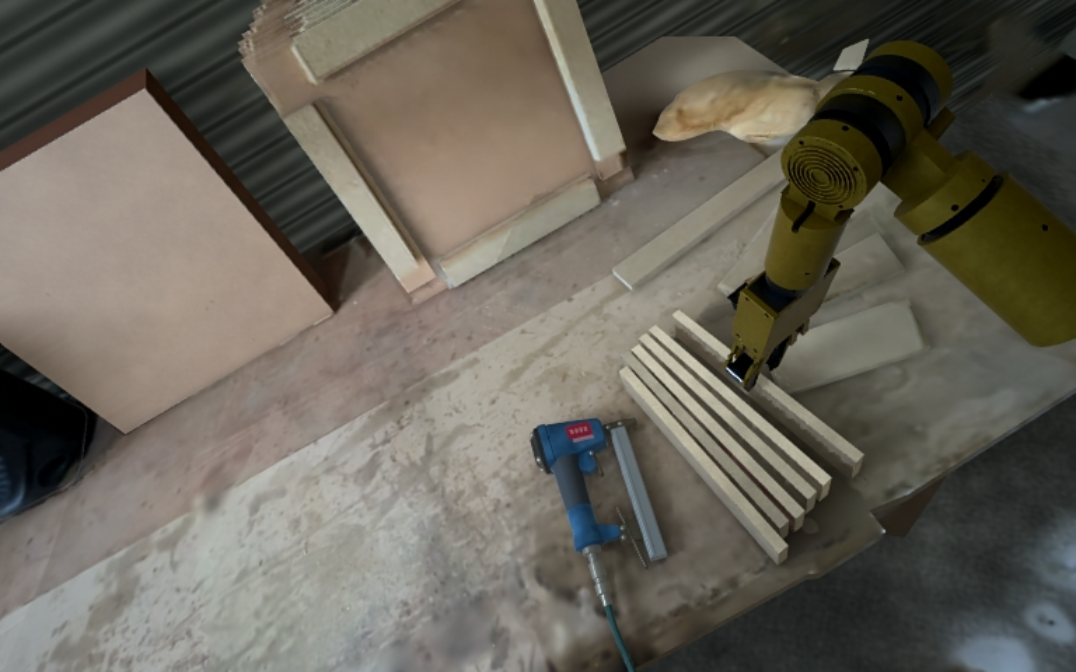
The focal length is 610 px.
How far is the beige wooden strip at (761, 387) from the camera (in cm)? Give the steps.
Actual size ≈ 29.6 cm
Endpoints: (672, 315), (859, 468)
Apparent size = √((859 - 672)² + (468 - 315)²) = 242 px
Distance = focal length × actual size / apparent size = 610 × 29.6 / 242 = 74.6 cm
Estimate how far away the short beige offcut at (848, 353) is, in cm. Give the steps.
Actual size ≈ 7.9 cm
Endpoints: (837, 320), (855, 374)
Apparent size = √((855 - 837)² + (374 - 320)²) = 57 px
Distance = focal length × actual size / apparent size = 610 × 7.9 / 57 = 84.5 cm
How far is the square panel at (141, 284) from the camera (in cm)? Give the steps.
Actual size ≈ 46.0 cm
Endpoints: (56, 140), (203, 388)
Apparent size = √((203 - 56)² + (388 - 140)²) = 288 px
Distance = focal length × actual size / apparent size = 610 × 46.0 / 288 = 97.4 cm
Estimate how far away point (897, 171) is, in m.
0.42
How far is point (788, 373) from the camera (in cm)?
79.8
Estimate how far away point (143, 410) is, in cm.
112.2
